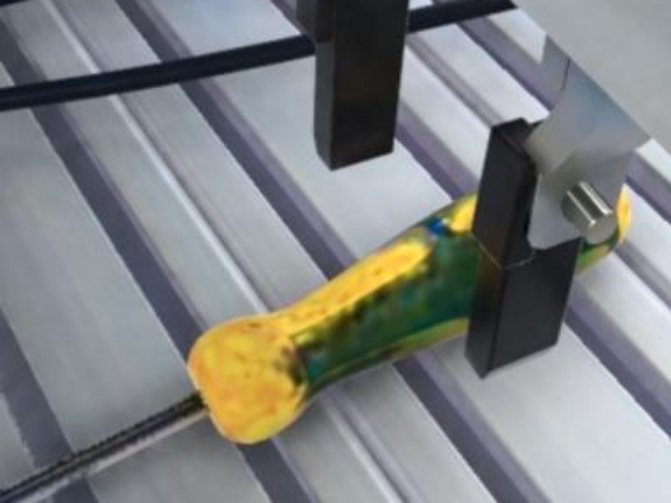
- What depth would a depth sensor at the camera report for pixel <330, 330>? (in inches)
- Approximately 9.2 in.
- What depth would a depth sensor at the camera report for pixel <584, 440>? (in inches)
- Approximately 9.4 in.
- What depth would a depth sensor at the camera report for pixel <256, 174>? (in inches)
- Approximately 12.2 in.
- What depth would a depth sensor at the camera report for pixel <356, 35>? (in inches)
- Approximately 9.0 in.
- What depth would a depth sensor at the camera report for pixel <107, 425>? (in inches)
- Approximately 9.9 in.
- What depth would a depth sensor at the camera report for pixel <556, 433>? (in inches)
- Approximately 9.5 in.
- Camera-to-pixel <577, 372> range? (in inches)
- Approximately 9.8 in.
